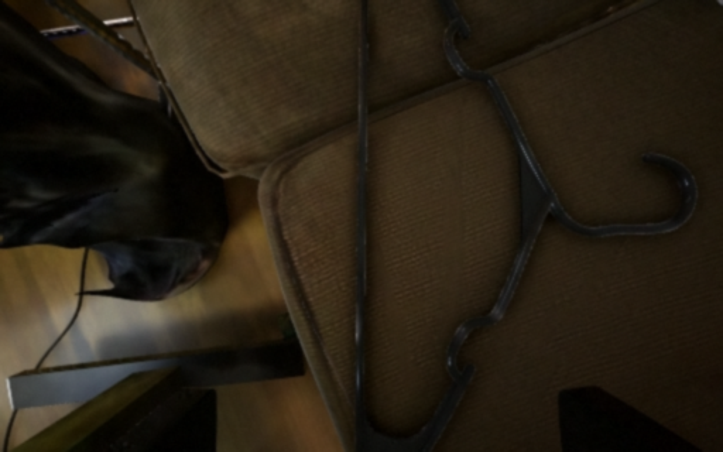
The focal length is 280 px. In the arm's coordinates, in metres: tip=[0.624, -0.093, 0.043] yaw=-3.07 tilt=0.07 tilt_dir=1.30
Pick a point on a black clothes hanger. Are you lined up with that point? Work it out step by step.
Black clothes hanger: at (533, 184)
Spot straight below the gripper: (373, 285)
Offset right in the picture ≈ 0.111 m
Offset up in the picture ≈ 0.071 m
Picture right, in the arm's axes = (cos(yaw), sin(yaw)) = (cos(-3.07), sin(-3.07)) = (-0.997, -0.072)
Picture up, in the arm's axes = (-sin(yaw), cos(yaw)) = (0.072, -0.997)
Move = offset right · picture right + offset up · picture up = 0.111 · (-0.997, -0.072) + 0.071 · (0.072, -0.997) = (-0.106, -0.079) m
New position = tip + move = (0.624, -0.093) + (-0.106, -0.079) = (0.518, -0.172) m
Distance to move = √((-0.106)² + (-0.079)²) = 0.132 m
Lined up (within 0.02 m)? 0.132 ≥ 0.02, so no
